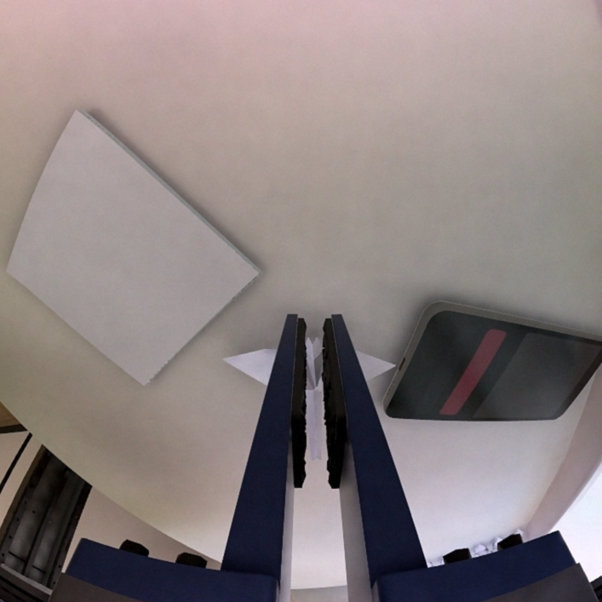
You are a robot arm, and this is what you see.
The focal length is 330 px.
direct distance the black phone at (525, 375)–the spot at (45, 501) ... 80 cm
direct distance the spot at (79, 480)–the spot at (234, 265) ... 75 cm
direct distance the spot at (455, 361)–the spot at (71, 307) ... 20 cm
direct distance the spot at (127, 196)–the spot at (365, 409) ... 12 cm
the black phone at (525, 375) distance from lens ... 16 cm
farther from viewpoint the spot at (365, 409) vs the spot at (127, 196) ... The spot at (127, 196)
